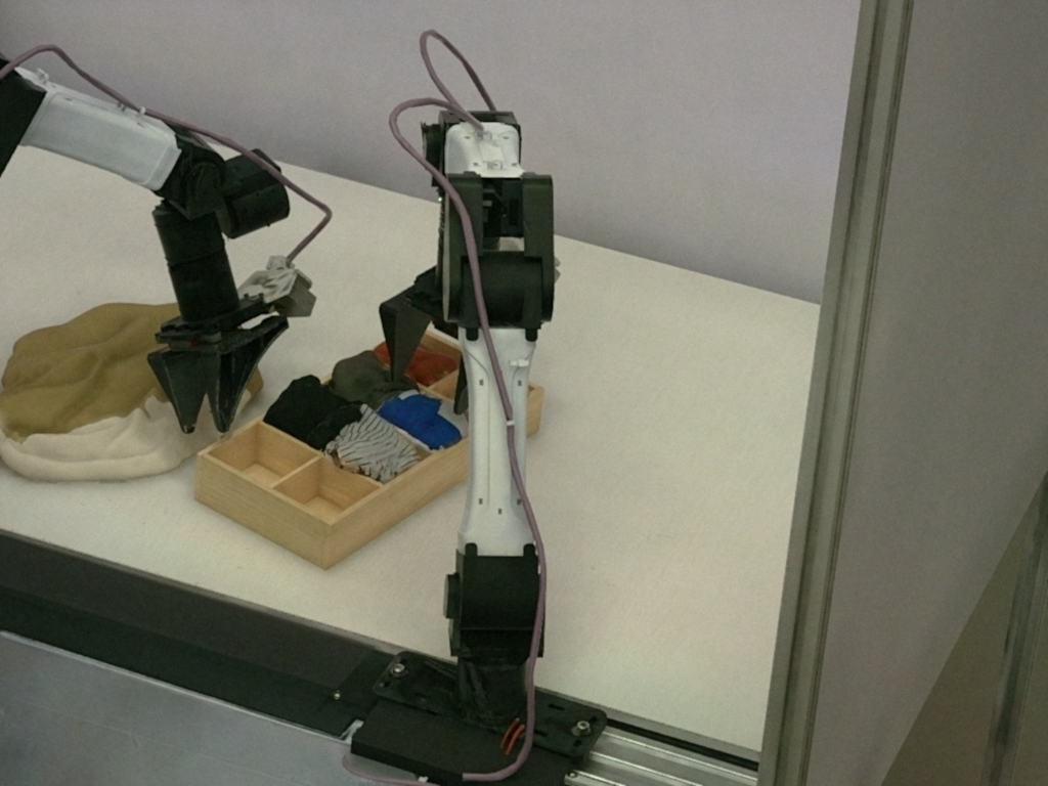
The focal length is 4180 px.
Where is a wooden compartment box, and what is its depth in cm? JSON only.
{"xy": [248, 467], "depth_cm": 390.1}
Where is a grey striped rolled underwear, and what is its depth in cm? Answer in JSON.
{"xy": [380, 449], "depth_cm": 383.3}
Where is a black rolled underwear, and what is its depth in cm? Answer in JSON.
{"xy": [331, 415], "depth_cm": 386.5}
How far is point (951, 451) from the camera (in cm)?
358.0
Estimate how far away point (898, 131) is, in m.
3.014
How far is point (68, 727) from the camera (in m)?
3.578
